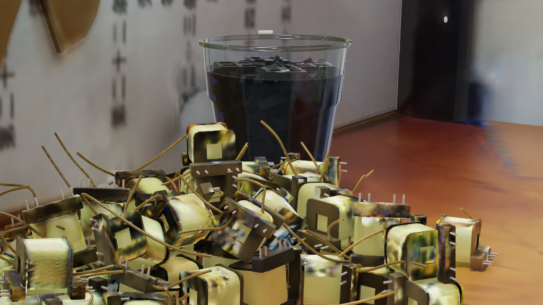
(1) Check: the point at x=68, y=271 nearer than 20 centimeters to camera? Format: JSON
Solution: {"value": false}
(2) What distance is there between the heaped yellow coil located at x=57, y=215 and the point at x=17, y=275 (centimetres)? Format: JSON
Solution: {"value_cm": 2.6}
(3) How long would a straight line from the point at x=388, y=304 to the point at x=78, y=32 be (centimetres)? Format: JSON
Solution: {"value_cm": 17.9}
